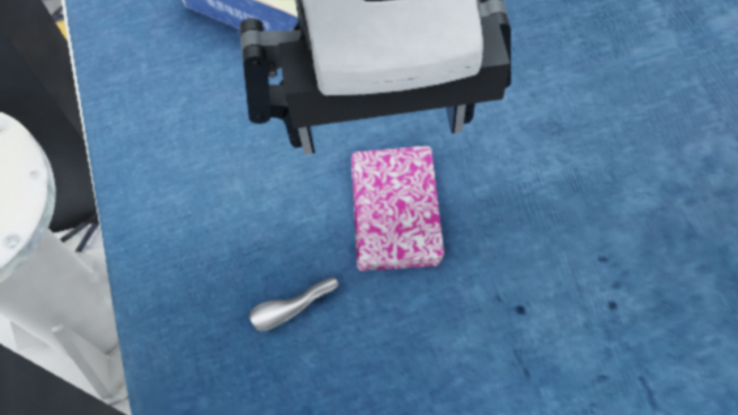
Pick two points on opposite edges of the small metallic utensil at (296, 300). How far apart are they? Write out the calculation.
Actual span ≈ 6.2 cm
Edge pixels: (252, 323), (336, 280)
Span in pixels = √((336 - 252)² + (323 - 280)²) = 94 px
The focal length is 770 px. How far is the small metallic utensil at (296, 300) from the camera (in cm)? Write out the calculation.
Distance from the camera = focal length × actual span / span in pixels = 770 × 6.2 / 94 = 50.8 cm
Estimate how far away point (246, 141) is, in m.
0.562
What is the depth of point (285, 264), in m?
0.524
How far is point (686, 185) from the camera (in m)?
0.556
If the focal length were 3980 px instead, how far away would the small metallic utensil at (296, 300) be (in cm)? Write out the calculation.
Distance from the camera = focal length × actual span / span in pixels = 3980 × 6.2 / 94 = 262.5 cm
